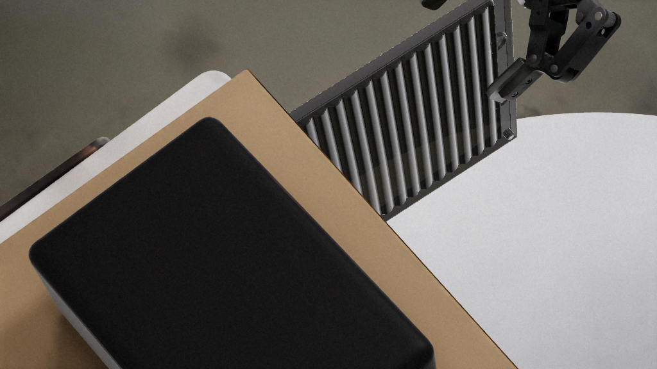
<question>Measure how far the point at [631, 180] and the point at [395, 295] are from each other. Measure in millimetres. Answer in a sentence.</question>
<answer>The Euclidean distance from the point at [631, 180] to the point at [395, 295] measures 1067mm.</answer>
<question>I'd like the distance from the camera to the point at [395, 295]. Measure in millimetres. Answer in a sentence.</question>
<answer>The estimated depth of the point at [395, 295] from the camera is 1017mm.</answer>
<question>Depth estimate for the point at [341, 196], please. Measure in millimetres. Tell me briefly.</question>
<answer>The depth of the point at [341, 196] is 1047mm.</answer>
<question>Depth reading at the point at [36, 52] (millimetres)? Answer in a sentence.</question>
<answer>The distance between the lens and the point at [36, 52] is 3084mm.</answer>
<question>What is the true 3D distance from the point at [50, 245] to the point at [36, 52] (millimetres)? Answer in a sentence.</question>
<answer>The vector from the point at [50, 245] to the point at [36, 52] has a length of 2155mm.</answer>
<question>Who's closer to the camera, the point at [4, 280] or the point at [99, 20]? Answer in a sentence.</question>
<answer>Out of the point at [4, 280] and the point at [99, 20], closest to the camera is the point at [4, 280].</answer>
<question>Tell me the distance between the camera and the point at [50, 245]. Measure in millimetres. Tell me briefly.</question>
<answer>Measured from the camera, the point at [50, 245] is 968mm away.</answer>
